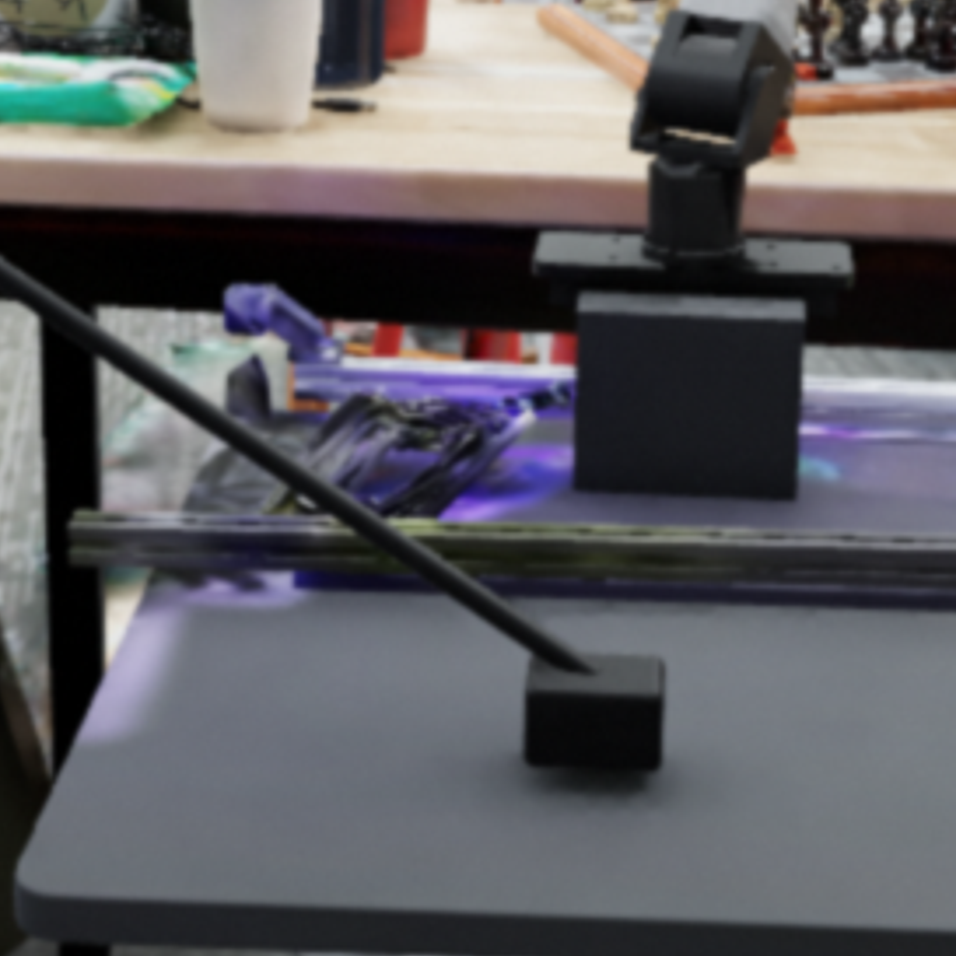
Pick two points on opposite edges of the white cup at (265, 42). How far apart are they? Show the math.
Actual size: about 9.3 cm
Edges: (192, 42), (317, 42)
Size in the image = 317 - 192 = 125 px
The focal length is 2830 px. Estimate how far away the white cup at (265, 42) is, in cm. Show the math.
Depth = focal length * actual size / size in the image = 2830 * 9.3 / 125 = 210.6 cm
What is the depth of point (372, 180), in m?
2.06
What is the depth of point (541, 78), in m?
2.33
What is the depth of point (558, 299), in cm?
177.9
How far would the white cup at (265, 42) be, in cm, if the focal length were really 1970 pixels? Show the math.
Depth = focal length * actual size / size in the image = 1970 * 9.3 / 125 = 146.6 cm
